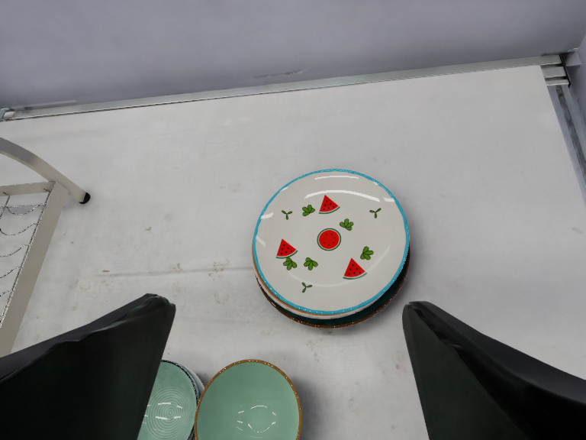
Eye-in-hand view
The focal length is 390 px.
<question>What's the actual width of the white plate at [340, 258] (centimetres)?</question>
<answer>20.7</answer>
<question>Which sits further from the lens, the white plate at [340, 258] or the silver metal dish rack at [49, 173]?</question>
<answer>silver metal dish rack</answer>
